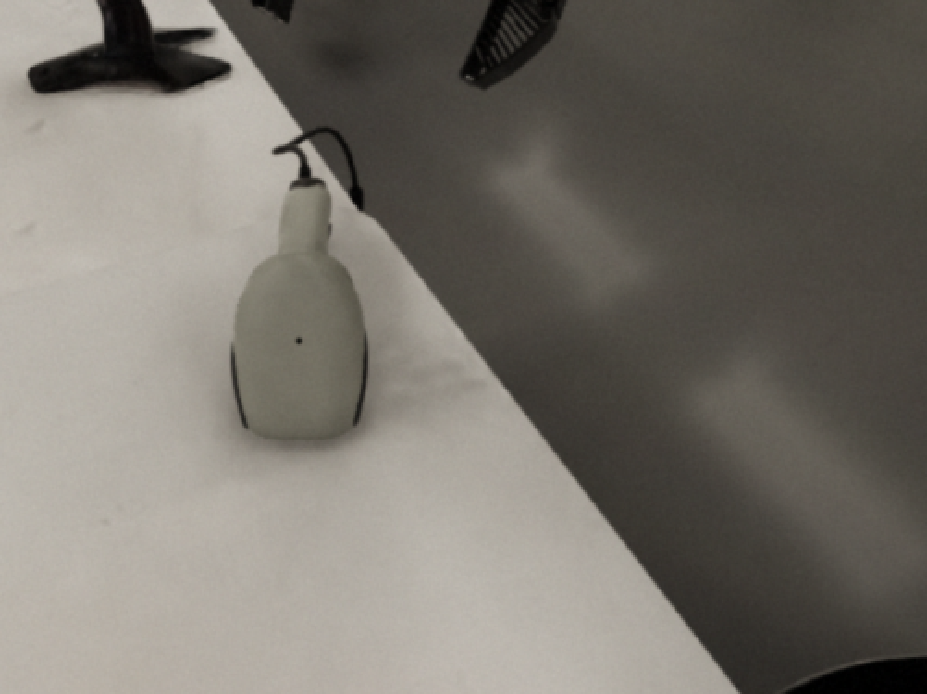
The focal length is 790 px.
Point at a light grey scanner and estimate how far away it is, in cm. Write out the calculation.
Pixel: (319, 324)
Endpoints: (238, 302), (360, 302)
Size in the image = 360 - 238 = 122 px
Actual size: about 6.0 cm
Distance from the camera = focal length * actual size / size in the image = 790 * 6.0 / 122 = 38.9 cm
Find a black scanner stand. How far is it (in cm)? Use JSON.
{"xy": [132, 63], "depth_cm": 71.7}
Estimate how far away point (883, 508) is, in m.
1.285
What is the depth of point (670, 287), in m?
1.623
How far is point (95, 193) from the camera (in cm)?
61.2
